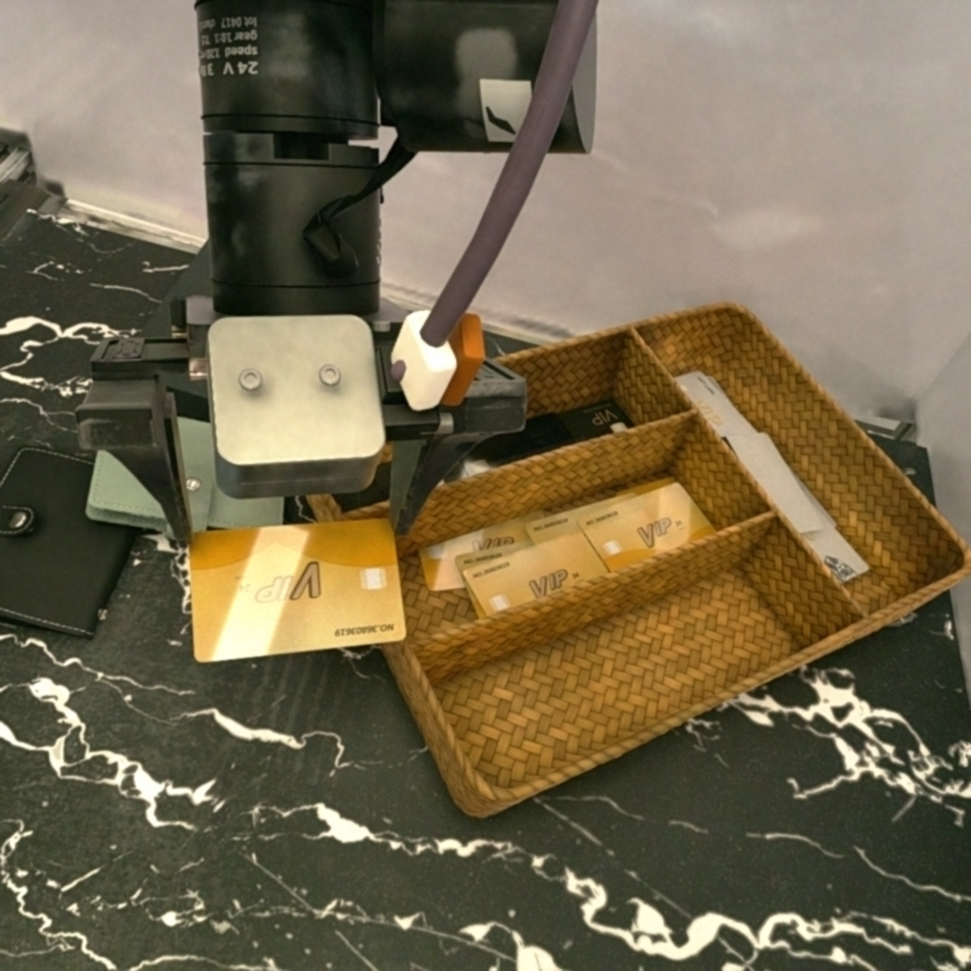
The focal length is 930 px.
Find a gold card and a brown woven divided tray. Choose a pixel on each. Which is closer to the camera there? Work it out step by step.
Gold card: at (250, 617), depth ~ 37.9 cm
Brown woven divided tray: at (697, 648), depth ~ 55.3 cm
Comparison: 37.9 < 55.3
Closer: gold card
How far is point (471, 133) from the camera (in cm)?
27.6
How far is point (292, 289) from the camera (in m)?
0.292
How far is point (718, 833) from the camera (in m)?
0.488
